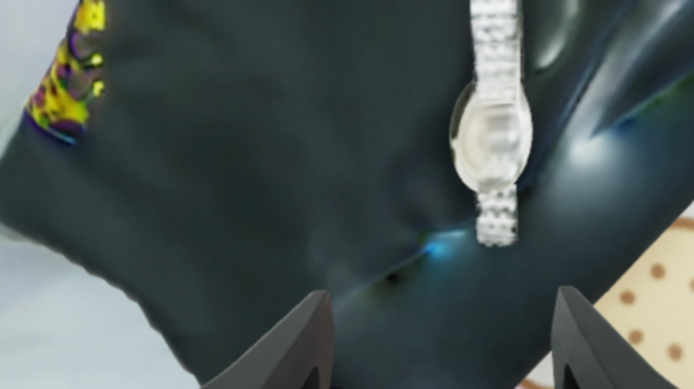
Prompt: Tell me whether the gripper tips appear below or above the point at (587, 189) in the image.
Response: below

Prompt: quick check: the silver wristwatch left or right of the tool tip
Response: right

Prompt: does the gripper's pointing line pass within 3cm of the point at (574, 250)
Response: no

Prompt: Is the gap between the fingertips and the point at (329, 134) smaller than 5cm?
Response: no

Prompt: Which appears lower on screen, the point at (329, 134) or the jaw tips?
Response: the jaw tips

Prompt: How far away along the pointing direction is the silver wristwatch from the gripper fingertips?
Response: roughly 7.5cm

